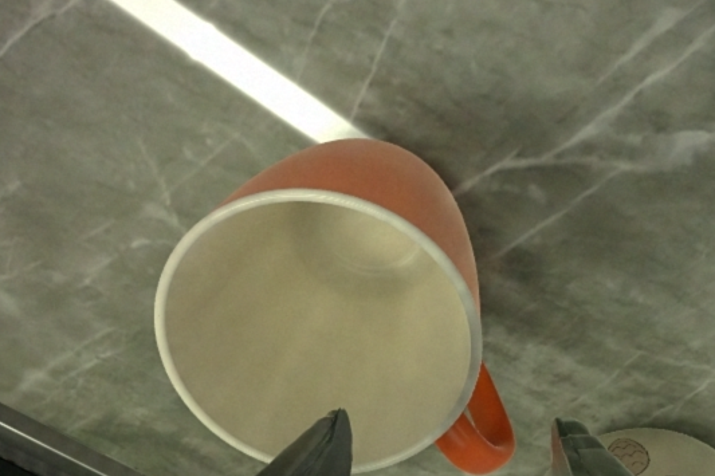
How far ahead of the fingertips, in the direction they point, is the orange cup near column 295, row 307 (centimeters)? 8.5
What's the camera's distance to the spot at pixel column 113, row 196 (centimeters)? 26.3
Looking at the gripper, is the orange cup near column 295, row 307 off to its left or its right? left
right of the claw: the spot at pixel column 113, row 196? No.
